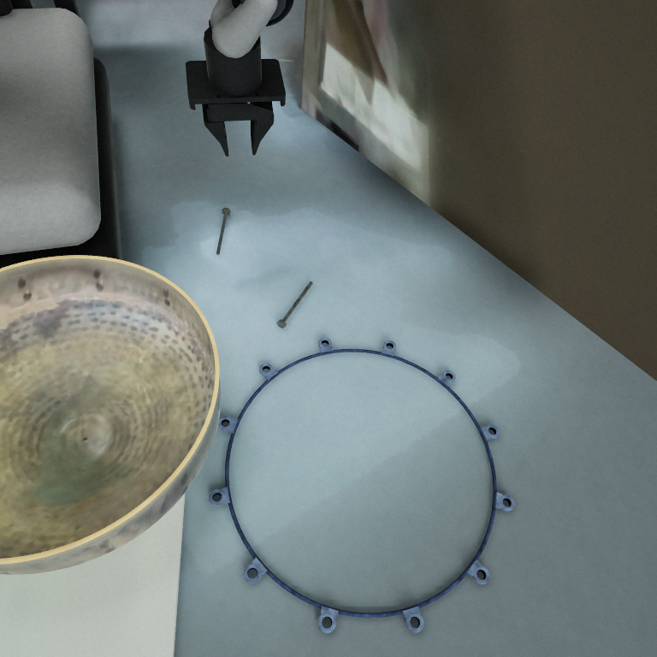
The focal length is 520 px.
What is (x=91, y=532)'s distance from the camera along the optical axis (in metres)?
0.53

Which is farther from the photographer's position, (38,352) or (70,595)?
(38,352)

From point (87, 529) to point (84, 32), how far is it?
0.73 metres

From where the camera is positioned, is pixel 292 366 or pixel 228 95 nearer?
pixel 228 95

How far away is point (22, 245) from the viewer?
59.7cm

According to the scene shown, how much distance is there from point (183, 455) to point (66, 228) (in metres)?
0.29

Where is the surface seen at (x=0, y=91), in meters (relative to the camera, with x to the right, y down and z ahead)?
(-0.419, -0.303, 0.665)

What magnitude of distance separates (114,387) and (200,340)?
131 mm

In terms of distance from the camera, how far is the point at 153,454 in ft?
1.94

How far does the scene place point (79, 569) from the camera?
21.39 inches

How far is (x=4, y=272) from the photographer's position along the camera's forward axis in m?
0.58

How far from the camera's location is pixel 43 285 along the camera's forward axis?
61.6 centimetres

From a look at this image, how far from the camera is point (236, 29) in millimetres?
483

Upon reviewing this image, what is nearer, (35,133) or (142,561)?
(142,561)

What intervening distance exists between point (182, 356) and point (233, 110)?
0.29 m

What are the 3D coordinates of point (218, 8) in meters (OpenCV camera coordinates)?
(-0.106, -0.310, 0.504)

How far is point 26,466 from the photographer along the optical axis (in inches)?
22.90

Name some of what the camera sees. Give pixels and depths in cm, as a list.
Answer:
- blue hoop [470, 569]: 57.6 cm
